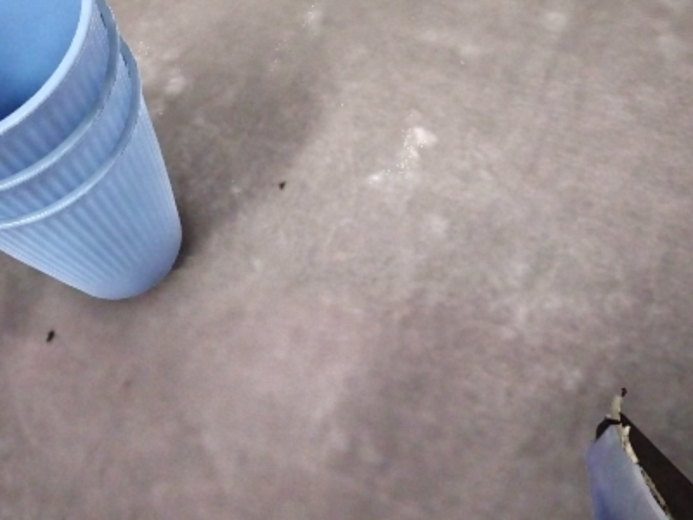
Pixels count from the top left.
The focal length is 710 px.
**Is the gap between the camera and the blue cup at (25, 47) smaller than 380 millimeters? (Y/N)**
Y

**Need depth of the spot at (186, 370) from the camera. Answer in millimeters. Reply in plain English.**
289 millimeters.

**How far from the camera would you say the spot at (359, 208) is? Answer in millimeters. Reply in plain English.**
The camera is 313 millimeters from the spot at (359, 208).

